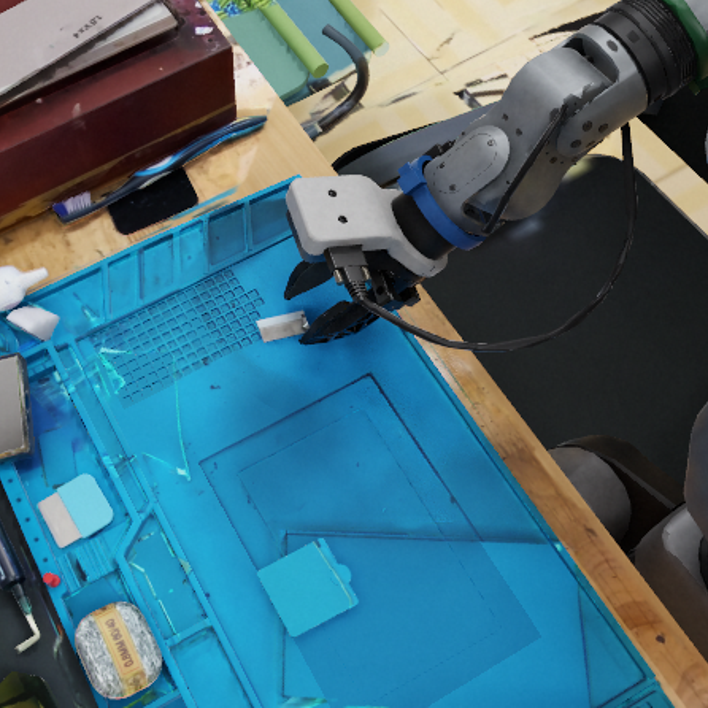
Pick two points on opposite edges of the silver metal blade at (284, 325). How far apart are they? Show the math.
True size ≈ 3.5 cm
Edge pixels: (260, 331), (307, 320)
Size in pixels = √((307 - 260)² + (331 - 320)²) = 48 px
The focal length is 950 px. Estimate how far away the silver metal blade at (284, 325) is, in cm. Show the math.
Distance from the camera = focal length × true size / size in pixels = 950 × 3.5 / 48 = 69.3 cm
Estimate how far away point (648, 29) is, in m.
0.516
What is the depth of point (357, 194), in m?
0.576
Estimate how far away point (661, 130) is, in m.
1.134
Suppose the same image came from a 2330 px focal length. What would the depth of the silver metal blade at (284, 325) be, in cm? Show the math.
Distance from the camera = focal length × true size / size in pixels = 2330 × 3.5 / 48 = 169.9 cm
